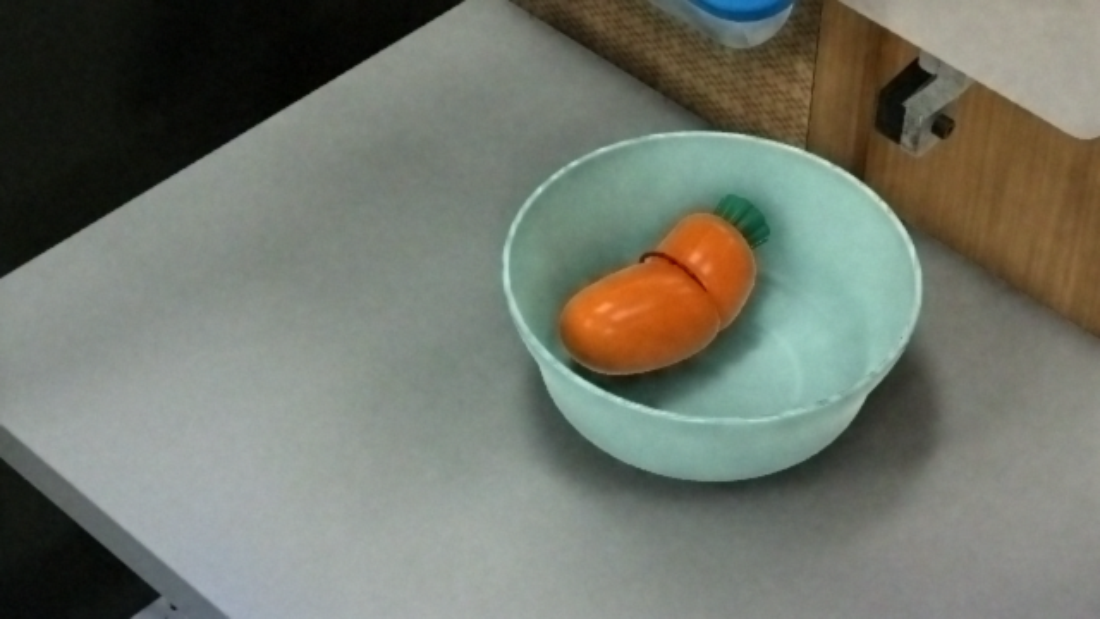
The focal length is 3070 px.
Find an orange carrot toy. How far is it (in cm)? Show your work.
Position in the image: (659, 317)
Opposite edges: (644, 254), (708, 344)
Span in pixels = √((708 - 644)² + (344 - 254)²) = 110 px
Physical span ≈ 3.5 cm
Depth = focal length × physical span / span in pixels = 3070 × 3.5 / 110 = 97.7 cm
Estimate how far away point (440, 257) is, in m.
1.012
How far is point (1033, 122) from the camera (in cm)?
96.1
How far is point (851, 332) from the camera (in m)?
0.975
